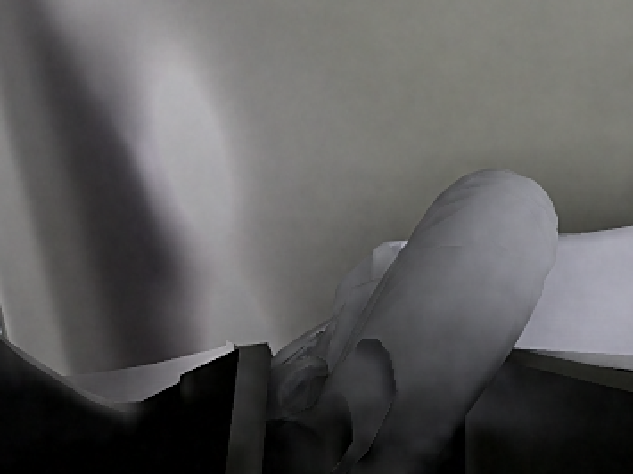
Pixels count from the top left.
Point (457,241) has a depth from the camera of 6.3 cm.
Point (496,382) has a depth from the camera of 6.8 cm.
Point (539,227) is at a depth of 6.7 cm.
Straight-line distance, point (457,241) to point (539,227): 0.8 cm.
